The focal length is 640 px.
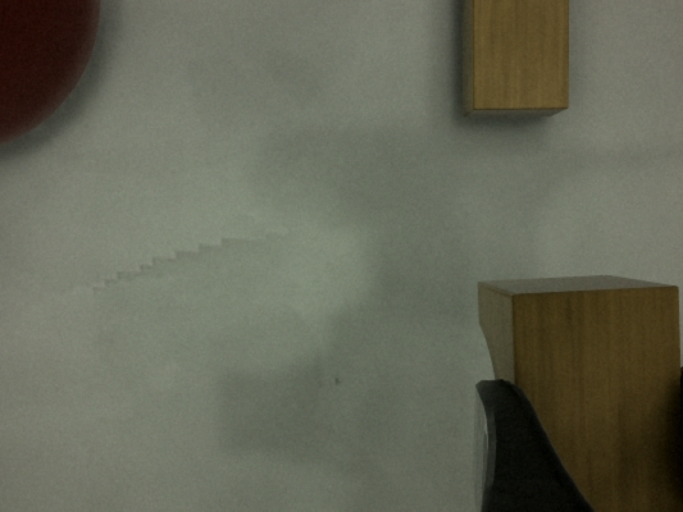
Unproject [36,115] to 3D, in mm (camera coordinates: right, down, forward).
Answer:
(-79, -36, 167)

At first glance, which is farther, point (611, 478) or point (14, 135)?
point (14, 135)

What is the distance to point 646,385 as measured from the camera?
10.9 centimetres

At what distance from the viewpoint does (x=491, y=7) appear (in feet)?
0.59

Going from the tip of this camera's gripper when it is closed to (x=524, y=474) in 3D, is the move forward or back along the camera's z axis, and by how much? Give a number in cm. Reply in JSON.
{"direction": "back", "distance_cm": 3.6}

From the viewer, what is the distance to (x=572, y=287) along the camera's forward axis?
0.376ft

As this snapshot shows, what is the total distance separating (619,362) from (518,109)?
94mm

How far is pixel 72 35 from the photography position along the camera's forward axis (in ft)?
0.52

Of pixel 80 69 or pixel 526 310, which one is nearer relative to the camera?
pixel 526 310

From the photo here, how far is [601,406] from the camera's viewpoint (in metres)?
0.11

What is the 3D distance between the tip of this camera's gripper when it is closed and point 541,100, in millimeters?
100

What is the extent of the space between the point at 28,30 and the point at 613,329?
13.5 centimetres

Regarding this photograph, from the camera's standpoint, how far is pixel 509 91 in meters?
0.18

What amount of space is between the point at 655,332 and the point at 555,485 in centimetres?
4.6

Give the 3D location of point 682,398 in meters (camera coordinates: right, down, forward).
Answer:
(0.059, 0.025, 0.109)

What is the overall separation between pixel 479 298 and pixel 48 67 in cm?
11.5

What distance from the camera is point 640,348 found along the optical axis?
0.358 ft

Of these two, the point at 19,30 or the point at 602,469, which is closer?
the point at 602,469

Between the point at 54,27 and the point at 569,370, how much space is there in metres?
0.14

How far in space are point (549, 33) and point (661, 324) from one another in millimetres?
103

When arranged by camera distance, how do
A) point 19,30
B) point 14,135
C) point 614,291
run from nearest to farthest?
1. point 614,291
2. point 19,30
3. point 14,135

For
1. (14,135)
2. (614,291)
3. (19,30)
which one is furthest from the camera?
(14,135)

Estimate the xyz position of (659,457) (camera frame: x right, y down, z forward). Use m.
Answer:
(0.055, 0.035, 0.110)

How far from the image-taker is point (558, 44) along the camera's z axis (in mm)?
180

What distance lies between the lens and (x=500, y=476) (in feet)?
0.26

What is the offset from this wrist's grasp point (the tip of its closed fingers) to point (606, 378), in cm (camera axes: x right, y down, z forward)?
(0.1, -0.8, -0.5)
